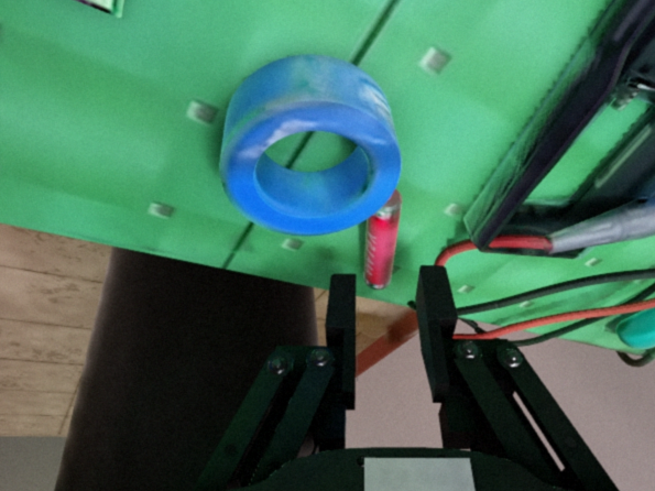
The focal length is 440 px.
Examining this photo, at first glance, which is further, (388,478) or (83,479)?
(83,479)

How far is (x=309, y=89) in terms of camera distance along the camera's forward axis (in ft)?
0.278

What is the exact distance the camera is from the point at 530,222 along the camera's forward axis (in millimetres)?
144

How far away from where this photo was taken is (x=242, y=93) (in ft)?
0.307

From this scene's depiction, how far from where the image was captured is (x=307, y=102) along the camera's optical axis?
3.27 inches

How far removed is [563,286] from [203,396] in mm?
151

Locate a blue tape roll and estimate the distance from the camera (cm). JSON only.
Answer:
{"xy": [351, 195], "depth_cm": 10.8}

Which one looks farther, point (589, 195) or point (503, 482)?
point (589, 195)

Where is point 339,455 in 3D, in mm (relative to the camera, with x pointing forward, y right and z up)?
(84, 2, -40)

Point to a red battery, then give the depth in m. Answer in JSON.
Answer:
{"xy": [378, 227], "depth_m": 0.127}

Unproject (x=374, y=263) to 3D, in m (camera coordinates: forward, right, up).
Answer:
(0.142, 0.016, -0.006)

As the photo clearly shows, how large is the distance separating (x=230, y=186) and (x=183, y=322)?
0.134 metres

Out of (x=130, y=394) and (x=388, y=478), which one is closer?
(x=388, y=478)

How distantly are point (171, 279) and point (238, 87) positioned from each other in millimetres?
153

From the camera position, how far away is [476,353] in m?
0.101

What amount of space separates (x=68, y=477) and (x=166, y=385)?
0.171 ft

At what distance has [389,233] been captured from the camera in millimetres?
129

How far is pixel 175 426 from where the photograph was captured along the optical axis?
0.185 meters

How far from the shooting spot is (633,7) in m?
0.084

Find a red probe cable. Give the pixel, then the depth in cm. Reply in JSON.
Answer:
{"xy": [574, 315], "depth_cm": 19.1}

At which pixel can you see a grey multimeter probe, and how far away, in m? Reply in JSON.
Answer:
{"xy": [641, 227], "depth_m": 0.121}
